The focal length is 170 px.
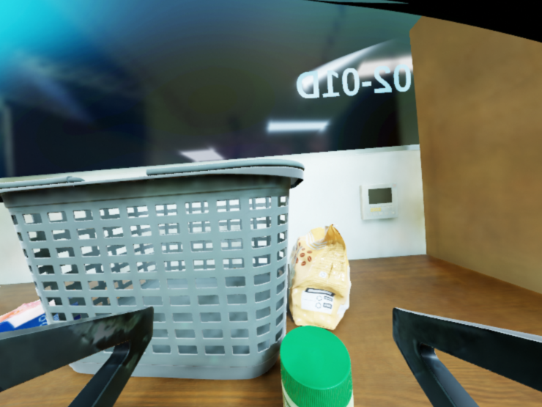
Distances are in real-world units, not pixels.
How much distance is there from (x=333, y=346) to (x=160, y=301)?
0.376 m

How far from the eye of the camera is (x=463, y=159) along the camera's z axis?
47.4 centimetres

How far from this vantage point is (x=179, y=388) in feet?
0.706

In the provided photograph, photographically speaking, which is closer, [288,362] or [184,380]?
[288,362]

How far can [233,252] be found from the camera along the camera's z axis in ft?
0.625

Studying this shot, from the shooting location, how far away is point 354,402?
192 mm

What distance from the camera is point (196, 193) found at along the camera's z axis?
0.185 m

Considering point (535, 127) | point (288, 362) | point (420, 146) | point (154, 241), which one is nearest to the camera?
point (288, 362)

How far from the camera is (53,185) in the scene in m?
0.177

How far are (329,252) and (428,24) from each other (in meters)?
0.761

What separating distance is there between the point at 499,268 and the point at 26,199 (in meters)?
0.901

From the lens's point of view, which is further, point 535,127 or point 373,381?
point 535,127

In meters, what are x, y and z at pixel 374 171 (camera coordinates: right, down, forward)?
(0.362, -0.109, 0.596)

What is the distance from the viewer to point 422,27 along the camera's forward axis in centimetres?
53.9

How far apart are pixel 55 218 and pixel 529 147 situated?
1335mm

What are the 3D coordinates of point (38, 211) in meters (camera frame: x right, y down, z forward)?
(-0.290, 0.011, 0.201)

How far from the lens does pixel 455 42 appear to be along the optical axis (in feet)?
1.518
